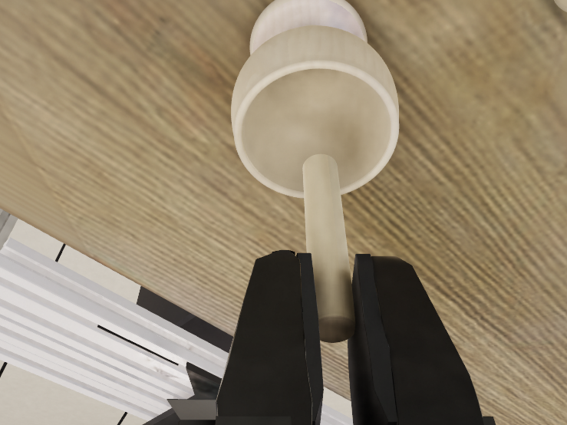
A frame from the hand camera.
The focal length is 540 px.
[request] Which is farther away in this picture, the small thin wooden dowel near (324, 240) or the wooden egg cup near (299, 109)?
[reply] the wooden egg cup
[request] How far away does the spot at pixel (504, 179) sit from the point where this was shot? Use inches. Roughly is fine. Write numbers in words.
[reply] nine inches
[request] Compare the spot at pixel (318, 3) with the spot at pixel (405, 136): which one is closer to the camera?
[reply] the spot at pixel (318, 3)
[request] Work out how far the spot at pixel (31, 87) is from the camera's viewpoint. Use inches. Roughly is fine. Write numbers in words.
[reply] eight inches
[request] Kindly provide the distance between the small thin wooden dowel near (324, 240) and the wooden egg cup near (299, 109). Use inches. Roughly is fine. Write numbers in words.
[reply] three inches
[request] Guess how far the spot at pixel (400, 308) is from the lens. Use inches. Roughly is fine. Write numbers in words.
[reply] four inches
